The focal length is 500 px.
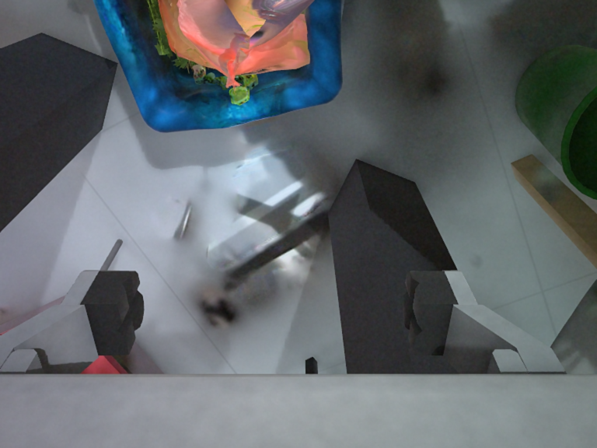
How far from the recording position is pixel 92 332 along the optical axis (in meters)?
0.132

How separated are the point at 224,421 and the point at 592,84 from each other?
2.726 ft

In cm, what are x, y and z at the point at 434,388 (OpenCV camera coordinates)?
(2.5, 3.0, 9.2)

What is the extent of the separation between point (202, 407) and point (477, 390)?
0.049m

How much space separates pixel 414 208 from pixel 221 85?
1.356 ft

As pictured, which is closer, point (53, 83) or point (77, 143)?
point (53, 83)

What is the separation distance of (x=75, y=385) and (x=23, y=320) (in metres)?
1.293

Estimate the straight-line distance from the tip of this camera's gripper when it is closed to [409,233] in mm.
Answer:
712

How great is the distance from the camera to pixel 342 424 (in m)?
0.085

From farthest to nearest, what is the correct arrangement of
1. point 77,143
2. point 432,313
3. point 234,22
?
point 77,143 > point 234,22 > point 432,313

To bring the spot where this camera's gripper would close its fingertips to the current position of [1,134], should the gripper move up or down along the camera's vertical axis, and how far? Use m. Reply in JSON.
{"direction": "up", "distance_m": 0.124}

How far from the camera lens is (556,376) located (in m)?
0.096

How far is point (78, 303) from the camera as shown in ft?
0.417

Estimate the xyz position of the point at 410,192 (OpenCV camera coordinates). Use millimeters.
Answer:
(224, -63, 1008)

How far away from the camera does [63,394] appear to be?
0.091m

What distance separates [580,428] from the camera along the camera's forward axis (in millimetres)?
84

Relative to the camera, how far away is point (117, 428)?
85mm

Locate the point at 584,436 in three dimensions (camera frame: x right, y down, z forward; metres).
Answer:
(0.047, 0.035, 0.083)

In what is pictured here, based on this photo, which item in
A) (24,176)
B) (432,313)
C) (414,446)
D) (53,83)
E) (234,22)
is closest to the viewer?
(414,446)

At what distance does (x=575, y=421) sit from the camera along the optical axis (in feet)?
0.281

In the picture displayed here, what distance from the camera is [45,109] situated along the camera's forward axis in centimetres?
68.6

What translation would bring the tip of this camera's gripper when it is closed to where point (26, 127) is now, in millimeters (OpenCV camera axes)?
(-330, -138, 479)

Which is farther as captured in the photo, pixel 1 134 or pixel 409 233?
pixel 409 233

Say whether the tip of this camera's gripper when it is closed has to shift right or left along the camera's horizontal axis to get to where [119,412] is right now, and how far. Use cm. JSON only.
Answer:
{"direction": "left", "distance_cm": 2.4}

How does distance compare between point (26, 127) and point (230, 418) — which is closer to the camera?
point (230, 418)

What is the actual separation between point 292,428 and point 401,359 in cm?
51.4

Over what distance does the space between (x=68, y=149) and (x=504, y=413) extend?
86.8cm
